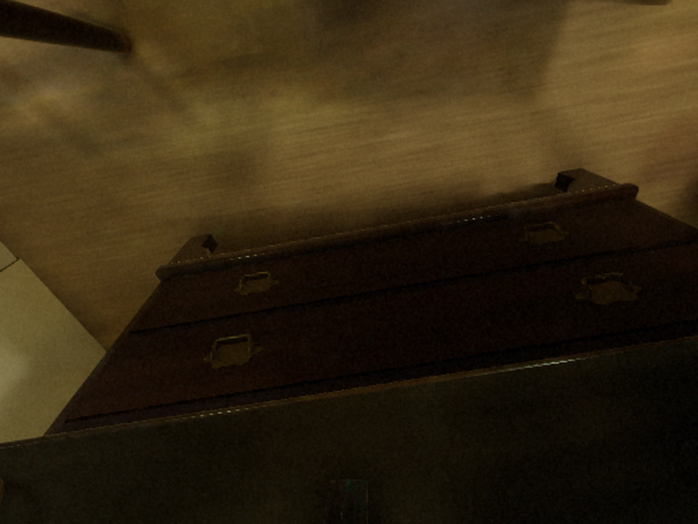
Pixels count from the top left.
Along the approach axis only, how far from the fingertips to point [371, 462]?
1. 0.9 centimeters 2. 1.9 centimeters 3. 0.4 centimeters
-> 2. 1.9 centimeters
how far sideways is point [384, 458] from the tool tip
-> right: 1.3 centimeters
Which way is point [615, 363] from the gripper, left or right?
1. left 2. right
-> 2. right
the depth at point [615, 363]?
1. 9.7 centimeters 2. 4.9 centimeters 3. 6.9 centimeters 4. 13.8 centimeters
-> 4. 13.8 centimeters
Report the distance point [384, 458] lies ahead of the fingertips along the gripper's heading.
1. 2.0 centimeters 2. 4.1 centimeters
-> 1. 2.0 centimeters
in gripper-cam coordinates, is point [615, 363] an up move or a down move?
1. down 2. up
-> 2. up
